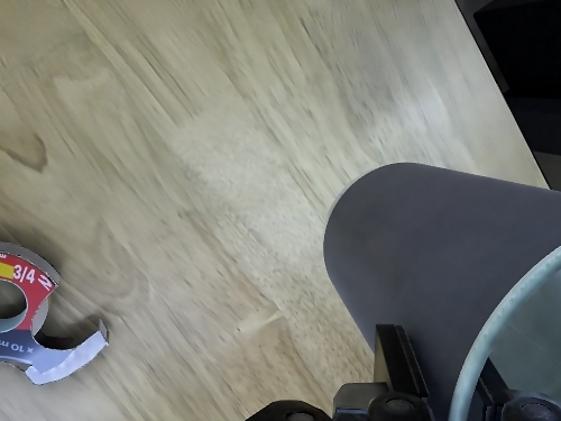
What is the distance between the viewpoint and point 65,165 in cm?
34.7

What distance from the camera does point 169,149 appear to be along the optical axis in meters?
0.36

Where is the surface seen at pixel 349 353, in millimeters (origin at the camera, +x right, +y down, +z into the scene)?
(44, 90, 411)

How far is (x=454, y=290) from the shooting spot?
151 millimetres

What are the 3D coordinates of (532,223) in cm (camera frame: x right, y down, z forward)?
(5.8, 0.3, 15.0)

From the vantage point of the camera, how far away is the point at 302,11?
0.36m

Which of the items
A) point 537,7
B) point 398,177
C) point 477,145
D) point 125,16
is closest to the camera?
point 398,177

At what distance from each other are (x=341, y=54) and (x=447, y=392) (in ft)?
0.86

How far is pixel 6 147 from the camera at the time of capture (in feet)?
1.11

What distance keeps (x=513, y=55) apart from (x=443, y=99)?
2.218ft

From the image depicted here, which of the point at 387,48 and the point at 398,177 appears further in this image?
the point at 387,48

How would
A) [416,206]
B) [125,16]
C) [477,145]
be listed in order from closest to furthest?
[416,206] → [125,16] → [477,145]

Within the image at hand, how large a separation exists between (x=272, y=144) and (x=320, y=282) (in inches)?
3.55

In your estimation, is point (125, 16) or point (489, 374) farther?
point (125, 16)

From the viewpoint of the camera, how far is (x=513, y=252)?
5.65 inches

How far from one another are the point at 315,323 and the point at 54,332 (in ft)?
0.50

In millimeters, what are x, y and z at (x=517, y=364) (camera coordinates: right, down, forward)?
(82, 53, 225)

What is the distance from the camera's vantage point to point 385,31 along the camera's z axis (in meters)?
0.37

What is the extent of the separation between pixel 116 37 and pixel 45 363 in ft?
0.58

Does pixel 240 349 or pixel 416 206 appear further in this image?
pixel 240 349

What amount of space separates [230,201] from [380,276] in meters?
0.19

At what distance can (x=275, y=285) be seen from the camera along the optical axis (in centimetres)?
39.0

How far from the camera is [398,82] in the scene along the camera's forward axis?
38.2cm
